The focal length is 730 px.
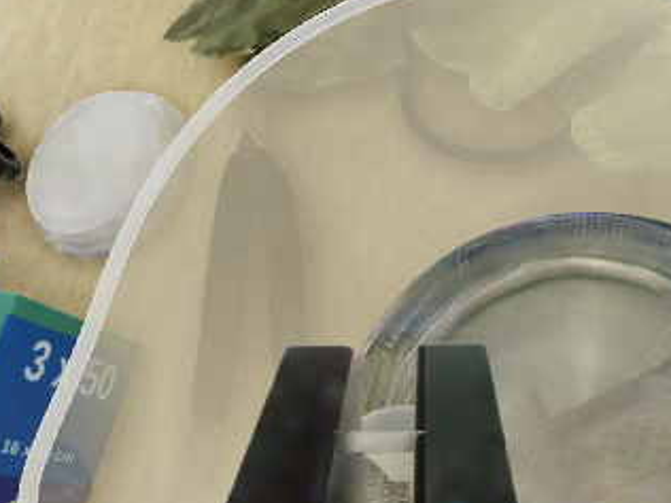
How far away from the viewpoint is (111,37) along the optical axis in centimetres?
42.7

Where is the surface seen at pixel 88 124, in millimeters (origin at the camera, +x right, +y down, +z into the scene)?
(-122, -63, 384)

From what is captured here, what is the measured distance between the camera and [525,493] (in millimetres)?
216

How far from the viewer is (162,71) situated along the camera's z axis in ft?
1.312

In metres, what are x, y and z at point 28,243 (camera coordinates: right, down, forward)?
(-0.154, -0.003, 0.392)

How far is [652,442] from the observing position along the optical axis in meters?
0.206

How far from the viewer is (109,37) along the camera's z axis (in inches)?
16.82

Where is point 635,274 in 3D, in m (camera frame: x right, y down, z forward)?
(0.097, 0.008, 0.224)

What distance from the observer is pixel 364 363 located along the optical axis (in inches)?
9.70

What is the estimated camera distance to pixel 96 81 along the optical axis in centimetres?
41.8

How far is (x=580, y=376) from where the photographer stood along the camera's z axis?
0.222m

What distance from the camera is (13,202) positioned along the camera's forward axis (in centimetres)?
40.8
